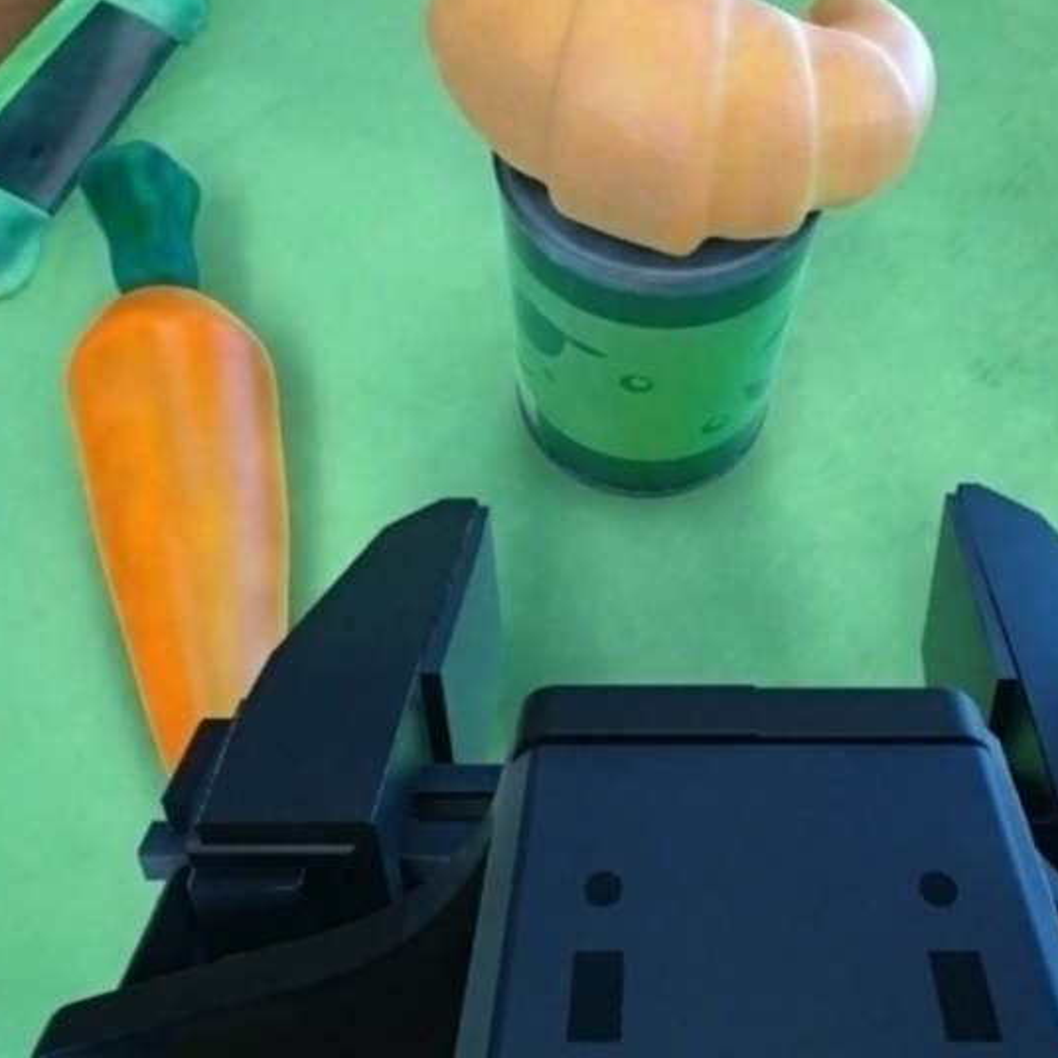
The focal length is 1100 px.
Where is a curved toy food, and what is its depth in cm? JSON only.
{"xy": [624, 93], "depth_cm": 11.5}
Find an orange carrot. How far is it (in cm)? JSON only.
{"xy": [178, 591], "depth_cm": 15.1}
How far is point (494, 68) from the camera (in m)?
0.124
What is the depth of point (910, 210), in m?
0.221
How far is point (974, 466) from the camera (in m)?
0.196
